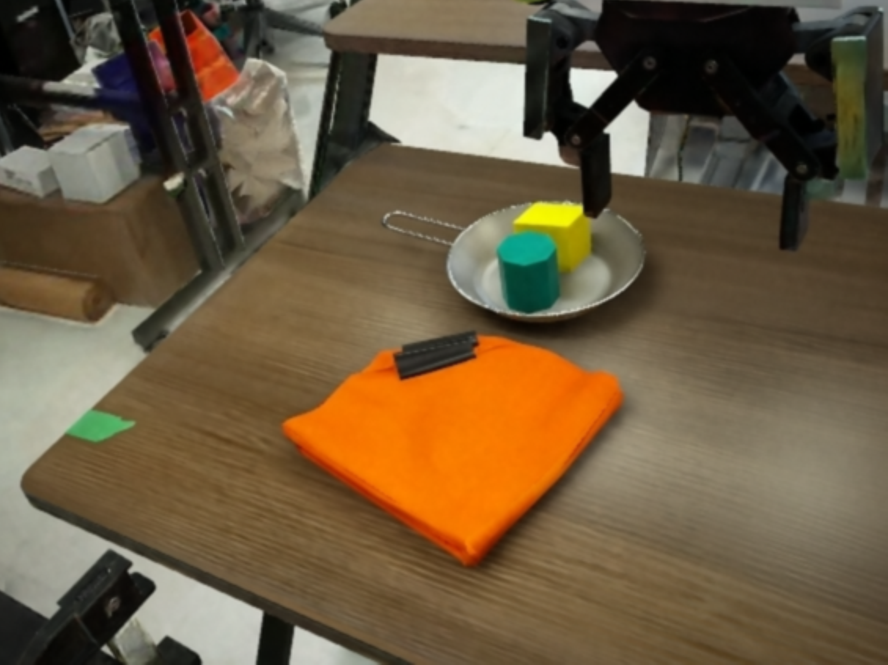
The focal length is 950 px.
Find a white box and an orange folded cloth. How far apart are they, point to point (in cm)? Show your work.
White box: pixel (95, 175), depth: about 184.2 cm
Orange folded cloth: pixel (390, 422), depth: about 56.3 cm
Difference across the image: about 64.0 cm
Depth difference = 184.2 - 56.3 = 127.9 cm
Total distance = sqrt(difference across the image^2 + depth difference^2) = sqrt(64.0^2 + 127.9^2) = 143.0 cm
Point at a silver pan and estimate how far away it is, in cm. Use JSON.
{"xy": [477, 260], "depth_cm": 69.2}
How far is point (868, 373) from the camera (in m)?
0.551
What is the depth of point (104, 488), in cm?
58.3
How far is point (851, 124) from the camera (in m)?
0.368
